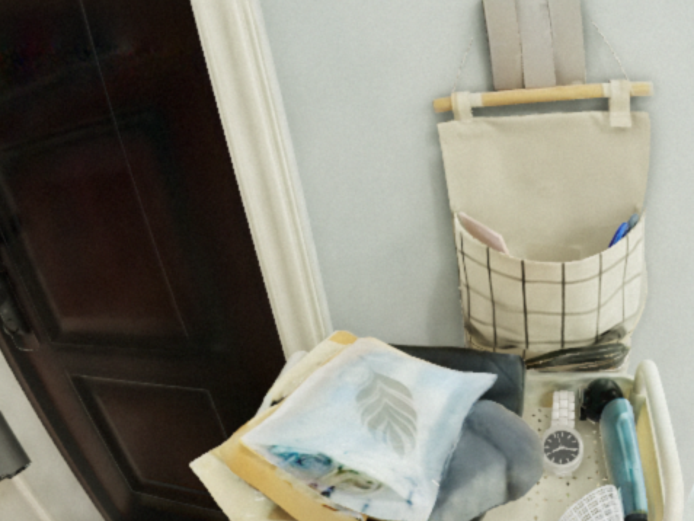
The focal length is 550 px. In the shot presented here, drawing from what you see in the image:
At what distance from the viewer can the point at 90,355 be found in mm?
1048

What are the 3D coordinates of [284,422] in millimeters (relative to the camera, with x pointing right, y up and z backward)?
(-47, -124, -401)

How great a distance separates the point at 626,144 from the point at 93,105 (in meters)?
0.728

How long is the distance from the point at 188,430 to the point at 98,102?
680 mm

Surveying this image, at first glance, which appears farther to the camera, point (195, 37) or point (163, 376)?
point (163, 376)

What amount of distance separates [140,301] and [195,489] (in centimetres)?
53.6

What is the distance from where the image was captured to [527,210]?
20.37 inches

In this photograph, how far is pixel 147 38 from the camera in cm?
68.2

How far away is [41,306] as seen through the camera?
1027 millimetres

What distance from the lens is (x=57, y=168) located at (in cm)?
83.4

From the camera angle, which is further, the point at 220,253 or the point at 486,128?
the point at 220,253

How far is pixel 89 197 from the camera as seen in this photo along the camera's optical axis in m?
0.844

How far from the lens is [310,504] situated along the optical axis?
0.357m

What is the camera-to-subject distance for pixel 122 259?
889 millimetres

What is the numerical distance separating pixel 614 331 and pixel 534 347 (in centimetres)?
8.4

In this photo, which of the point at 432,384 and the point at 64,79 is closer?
the point at 432,384

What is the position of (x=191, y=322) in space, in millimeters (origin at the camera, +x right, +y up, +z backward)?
(-269, -105, -912)
